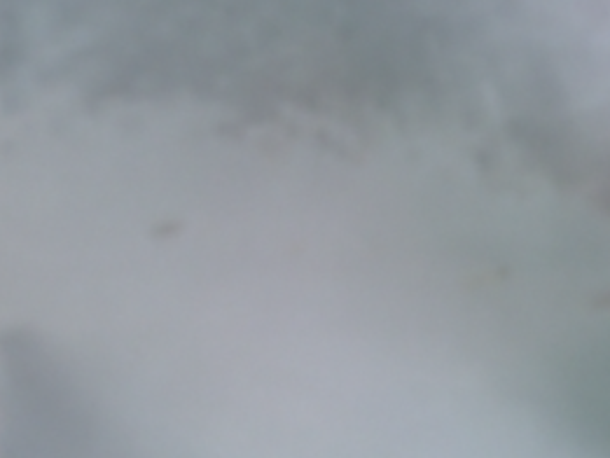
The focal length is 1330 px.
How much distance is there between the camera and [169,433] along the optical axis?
0.110 meters

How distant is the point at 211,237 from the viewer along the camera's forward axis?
0.112m

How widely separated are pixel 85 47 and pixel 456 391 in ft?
0.140

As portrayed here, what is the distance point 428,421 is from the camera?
0.360 feet

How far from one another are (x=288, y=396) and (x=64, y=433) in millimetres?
19

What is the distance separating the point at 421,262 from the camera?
0.111 m

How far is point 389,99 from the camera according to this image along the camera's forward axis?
0.370 ft

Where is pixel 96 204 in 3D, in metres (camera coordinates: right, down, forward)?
(-0.017, -0.002, 0.112)

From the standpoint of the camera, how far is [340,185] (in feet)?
0.368

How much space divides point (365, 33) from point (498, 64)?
0.038 feet

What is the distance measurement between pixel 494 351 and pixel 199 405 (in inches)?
0.98

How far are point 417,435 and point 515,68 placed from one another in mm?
32

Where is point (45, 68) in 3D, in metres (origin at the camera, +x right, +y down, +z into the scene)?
(-0.022, -0.014, 0.114)

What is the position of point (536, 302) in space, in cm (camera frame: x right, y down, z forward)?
(1.9, 0.6, 11.1)

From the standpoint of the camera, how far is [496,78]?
0.371 feet

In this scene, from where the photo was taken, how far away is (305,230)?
0.367ft

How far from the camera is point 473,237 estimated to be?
111mm
